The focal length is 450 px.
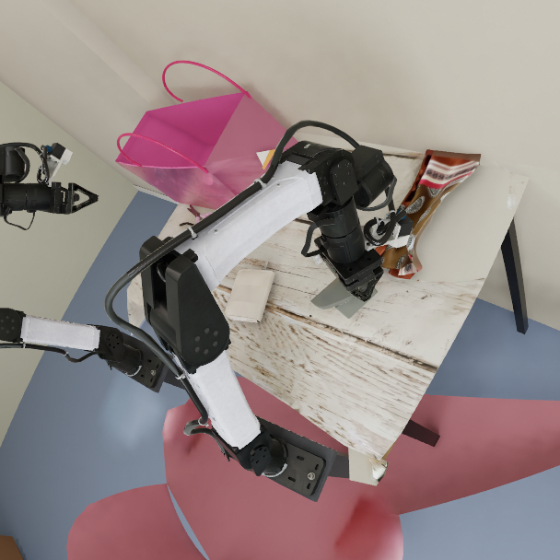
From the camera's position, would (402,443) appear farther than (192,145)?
No

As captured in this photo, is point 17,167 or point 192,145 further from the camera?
point 192,145

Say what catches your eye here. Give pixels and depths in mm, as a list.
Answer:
- pink tote bag (229,138): 967 mm
- beige zip wallet (247,289): 938 mm

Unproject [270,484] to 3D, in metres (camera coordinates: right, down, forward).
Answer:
(-0.031, 0.563, 1.152)

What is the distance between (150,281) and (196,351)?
0.298 ft

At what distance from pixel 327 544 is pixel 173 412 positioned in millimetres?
661

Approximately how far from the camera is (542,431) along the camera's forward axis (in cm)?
83.1

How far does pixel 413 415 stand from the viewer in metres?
1.009

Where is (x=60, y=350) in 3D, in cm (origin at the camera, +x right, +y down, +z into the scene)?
(-46.5, 14.5, 86.2)

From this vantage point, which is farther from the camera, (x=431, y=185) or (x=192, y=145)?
(x=192, y=145)

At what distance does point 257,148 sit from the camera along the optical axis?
102.4cm

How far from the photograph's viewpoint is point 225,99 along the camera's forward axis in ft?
3.421

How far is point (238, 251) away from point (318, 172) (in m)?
0.131

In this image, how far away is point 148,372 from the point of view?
3.290ft

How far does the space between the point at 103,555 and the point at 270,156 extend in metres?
1.059

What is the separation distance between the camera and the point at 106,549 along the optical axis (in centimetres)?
91.9

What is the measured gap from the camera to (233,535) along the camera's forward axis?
1121mm

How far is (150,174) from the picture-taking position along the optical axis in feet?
3.695
